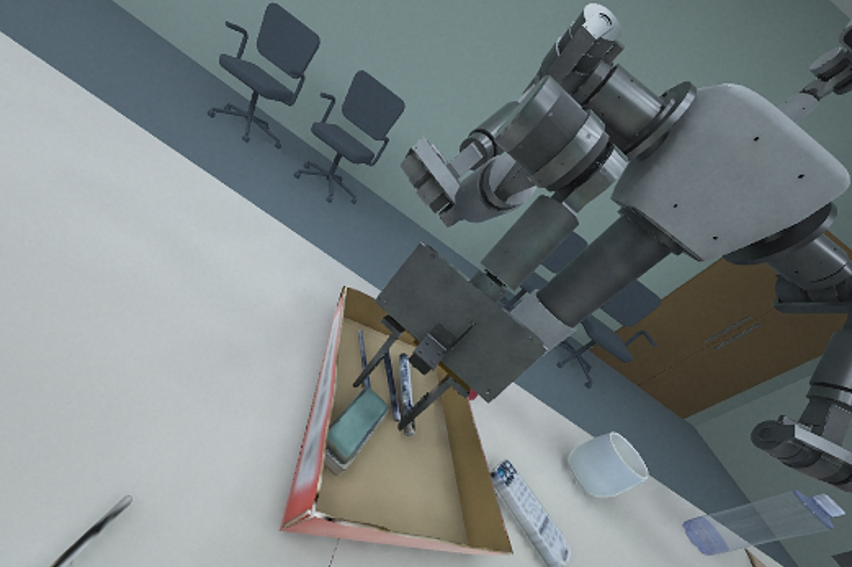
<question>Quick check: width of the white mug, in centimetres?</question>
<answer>12.7 cm or so.</answer>
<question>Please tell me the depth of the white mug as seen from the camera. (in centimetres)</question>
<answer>It's about 52.7 cm away.</answer>
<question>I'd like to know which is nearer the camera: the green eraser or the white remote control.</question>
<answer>It's the green eraser.</answer>
